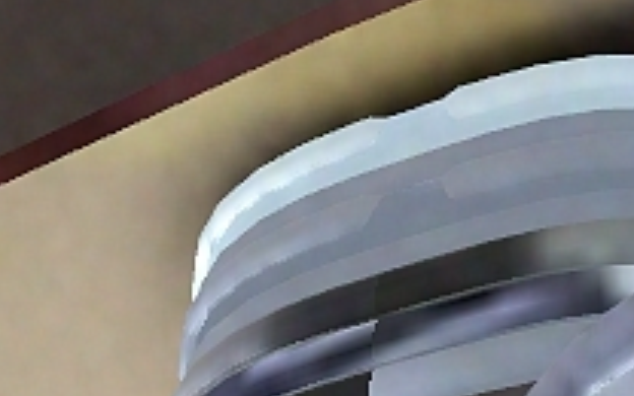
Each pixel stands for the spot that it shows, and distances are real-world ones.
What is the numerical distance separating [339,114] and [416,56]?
0.02 m

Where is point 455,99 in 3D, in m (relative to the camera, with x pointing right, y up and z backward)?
(0.020, 0.014, -0.210)

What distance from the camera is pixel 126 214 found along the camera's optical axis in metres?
0.24

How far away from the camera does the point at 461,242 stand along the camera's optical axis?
0.19m

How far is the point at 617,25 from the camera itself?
0.20 meters

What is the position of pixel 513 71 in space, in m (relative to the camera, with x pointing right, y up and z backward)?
(0.029, 0.019, -0.212)

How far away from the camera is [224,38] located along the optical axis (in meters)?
0.13

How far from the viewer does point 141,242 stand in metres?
0.24

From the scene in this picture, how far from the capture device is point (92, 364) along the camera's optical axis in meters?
0.27

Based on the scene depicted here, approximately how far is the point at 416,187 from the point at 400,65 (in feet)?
0.07

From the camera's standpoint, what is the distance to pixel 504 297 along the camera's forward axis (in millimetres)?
180

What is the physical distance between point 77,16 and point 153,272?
109 millimetres

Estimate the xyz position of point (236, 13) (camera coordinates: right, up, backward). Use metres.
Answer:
(-0.007, 0.016, -0.130)

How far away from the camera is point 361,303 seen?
192mm

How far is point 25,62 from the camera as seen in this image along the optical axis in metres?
0.15
